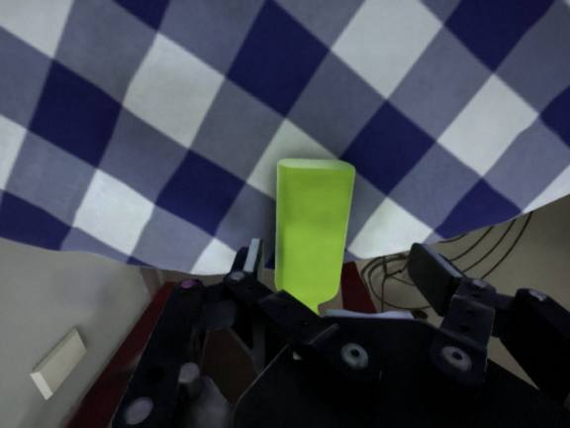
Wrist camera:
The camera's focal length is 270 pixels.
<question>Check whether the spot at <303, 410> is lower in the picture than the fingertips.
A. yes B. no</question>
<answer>A</answer>
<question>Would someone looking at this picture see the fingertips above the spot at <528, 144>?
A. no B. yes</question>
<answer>A</answer>
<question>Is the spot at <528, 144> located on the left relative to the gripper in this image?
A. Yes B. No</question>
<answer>B</answer>
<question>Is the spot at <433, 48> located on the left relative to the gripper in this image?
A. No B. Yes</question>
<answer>A</answer>
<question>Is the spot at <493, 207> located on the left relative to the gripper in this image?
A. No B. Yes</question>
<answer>A</answer>
